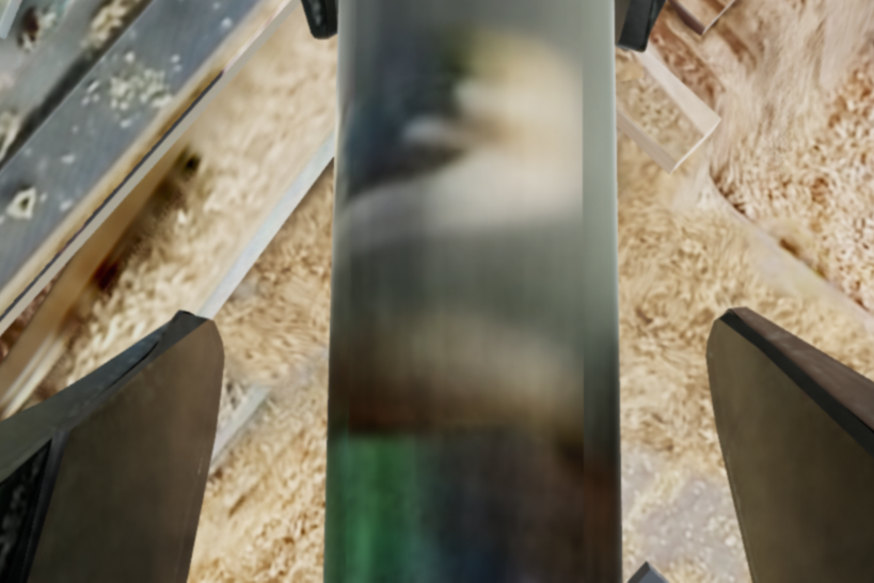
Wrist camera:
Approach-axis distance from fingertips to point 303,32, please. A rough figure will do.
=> Around 0.25 m.
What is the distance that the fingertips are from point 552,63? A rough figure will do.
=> Around 0.04 m.
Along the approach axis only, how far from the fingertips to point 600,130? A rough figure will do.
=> Around 0.02 m.
